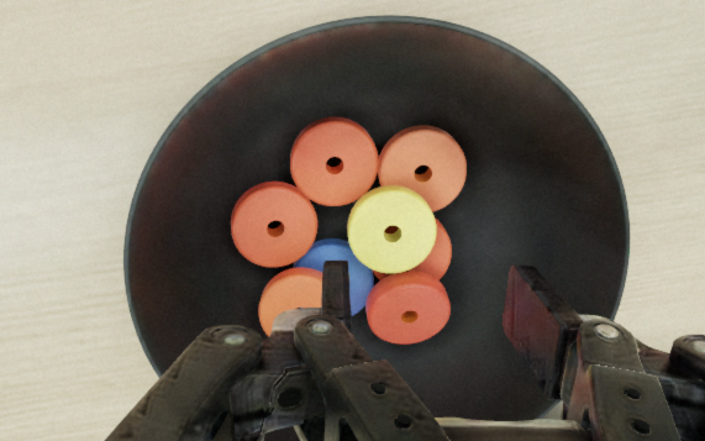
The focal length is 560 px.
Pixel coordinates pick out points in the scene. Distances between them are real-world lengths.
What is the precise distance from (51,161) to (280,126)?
0.10 m

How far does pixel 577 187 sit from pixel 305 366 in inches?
5.42

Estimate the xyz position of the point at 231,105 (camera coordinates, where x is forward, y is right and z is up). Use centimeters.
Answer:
(20.2, -4.4, 4.2)

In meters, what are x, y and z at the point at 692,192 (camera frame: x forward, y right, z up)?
(0.261, 0.156, 0.013)

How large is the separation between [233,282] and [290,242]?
0.107 ft

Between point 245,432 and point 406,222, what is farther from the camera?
point 406,222

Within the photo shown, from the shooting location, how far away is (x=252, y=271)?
25.0cm

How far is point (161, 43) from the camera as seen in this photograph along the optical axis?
0.22 m

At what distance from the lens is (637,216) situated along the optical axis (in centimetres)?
26.3

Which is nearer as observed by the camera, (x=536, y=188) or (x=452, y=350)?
(x=536, y=188)

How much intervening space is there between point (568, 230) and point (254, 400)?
0.15m

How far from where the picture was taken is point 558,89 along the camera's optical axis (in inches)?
6.85

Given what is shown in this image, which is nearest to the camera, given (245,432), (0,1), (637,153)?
(245,432)

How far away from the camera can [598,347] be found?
12.0 centimetres

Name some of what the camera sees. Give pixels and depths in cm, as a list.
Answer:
- yellow disc [404,243]: 23.2 cm
- red disc [427,305]: 24.1 cm

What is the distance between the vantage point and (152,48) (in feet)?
0.73

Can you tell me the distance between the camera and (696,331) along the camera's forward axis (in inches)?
11.26

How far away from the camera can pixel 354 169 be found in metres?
0.23
